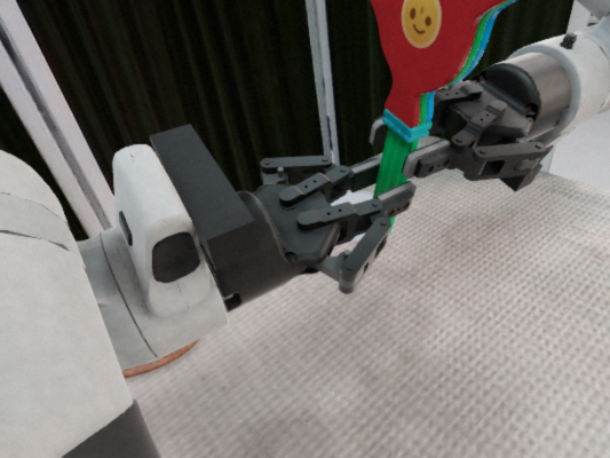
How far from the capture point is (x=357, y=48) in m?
0.785

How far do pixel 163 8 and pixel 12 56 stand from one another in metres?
0.208

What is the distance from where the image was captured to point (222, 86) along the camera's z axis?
2.262ft

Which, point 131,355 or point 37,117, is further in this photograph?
point 37,117

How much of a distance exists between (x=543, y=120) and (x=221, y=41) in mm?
532

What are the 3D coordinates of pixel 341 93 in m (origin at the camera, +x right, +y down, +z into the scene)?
(0.082, -0.297, 0.835)

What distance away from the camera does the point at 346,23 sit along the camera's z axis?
0.758m

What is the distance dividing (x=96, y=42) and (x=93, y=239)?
44.4cm

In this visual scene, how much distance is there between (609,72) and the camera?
32.5cm

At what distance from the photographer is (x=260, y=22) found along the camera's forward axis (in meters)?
0.689

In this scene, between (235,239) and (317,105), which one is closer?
(235,239)

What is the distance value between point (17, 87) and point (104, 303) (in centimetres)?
45.4

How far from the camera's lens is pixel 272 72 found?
29.14 inches

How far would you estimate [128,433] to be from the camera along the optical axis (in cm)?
12.7

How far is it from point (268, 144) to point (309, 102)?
132 millimetres

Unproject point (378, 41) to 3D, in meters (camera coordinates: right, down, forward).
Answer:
(0.152, -0.385, 0.783)

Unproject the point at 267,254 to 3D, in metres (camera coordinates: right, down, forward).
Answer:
(-0.023, 0.016, 0.246)

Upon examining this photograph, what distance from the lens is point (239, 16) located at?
659 millimetres

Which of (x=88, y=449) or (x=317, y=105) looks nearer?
(x=88, y=449)

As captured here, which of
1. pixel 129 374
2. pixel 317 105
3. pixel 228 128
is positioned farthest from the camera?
pixel 317 105

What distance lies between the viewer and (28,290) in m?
0.131

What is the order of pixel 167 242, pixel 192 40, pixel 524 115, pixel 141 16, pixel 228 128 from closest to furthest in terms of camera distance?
1. pixel 167 242
2. pixel 524 115
3. pixel 141 16
4. pixel 192 40
5. pixel 228 128

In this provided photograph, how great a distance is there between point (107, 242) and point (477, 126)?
0.268m
